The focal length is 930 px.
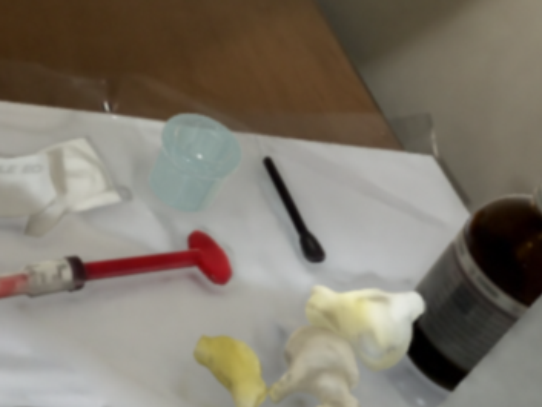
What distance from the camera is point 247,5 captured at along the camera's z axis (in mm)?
566

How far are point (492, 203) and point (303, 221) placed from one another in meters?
0.092

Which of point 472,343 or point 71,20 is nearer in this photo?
point 472,343

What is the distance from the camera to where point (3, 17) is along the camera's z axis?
0.452m

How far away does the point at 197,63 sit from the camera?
1.626ft

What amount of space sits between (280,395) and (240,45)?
24.5 centimetres

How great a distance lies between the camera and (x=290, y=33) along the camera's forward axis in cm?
56.4

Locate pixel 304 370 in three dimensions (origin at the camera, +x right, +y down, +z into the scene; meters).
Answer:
(0.012, 0.061, 0.346)

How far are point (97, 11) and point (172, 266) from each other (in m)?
0.185

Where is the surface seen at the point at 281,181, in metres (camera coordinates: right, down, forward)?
(0.005, -0.010, 0.443)

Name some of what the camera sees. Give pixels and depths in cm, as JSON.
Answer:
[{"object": "white paper strip", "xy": [8, 197], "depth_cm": 35.9}, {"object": "small translucent container", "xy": [183, 152], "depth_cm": 38.5}]

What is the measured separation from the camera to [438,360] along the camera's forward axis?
0.382 metres

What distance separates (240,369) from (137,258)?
0.194 feet

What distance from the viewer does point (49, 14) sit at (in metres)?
0.471

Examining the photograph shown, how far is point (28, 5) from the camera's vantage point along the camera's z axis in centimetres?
46.9

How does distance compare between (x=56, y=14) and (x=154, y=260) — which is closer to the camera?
(x=154, y=260)

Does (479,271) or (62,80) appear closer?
(479,271)

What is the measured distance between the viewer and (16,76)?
0.424 meters
